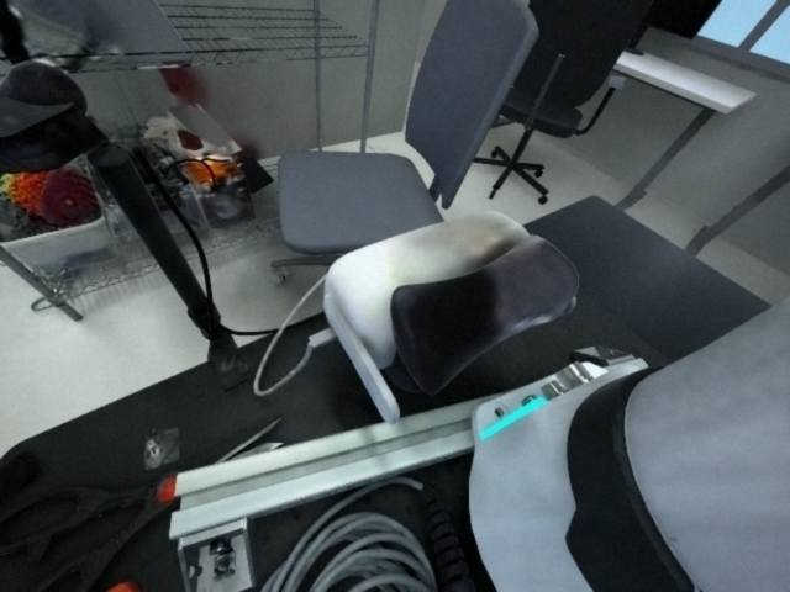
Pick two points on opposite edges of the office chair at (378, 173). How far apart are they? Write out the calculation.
Real size ≈ 109.8 cm
Endpoints: (269, 275), (537, 26)
Size in pixels = √((537 - 269)² + (275 - 26)²) = 366 px
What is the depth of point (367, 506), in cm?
24.9
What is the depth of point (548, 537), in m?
0.156
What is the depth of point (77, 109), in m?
0.136
